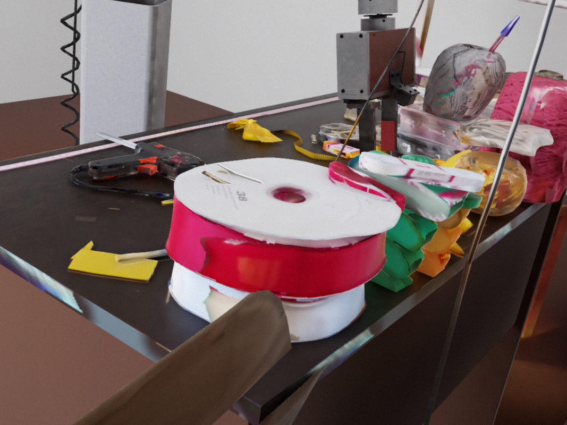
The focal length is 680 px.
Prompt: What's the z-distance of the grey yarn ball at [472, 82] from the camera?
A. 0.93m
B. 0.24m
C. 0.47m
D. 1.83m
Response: A. 0.93m

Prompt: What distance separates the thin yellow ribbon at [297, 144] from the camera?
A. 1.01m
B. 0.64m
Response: A. 1.01m

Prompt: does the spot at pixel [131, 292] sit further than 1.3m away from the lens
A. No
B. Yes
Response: A. No

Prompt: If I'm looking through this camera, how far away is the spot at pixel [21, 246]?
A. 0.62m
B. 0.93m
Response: A. 0.62m

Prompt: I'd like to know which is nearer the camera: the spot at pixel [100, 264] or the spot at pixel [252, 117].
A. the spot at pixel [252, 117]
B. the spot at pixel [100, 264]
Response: B. the spot at pixel [100, 264]

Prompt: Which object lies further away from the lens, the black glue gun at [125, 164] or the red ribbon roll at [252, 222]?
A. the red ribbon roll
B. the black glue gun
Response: B. the black glue gun

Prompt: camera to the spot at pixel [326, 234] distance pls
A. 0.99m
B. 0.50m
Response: B. 0.50m

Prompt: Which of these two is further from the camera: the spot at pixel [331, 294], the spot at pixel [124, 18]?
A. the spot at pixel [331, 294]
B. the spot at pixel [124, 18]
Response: B. the spot at pixel [124, 18]

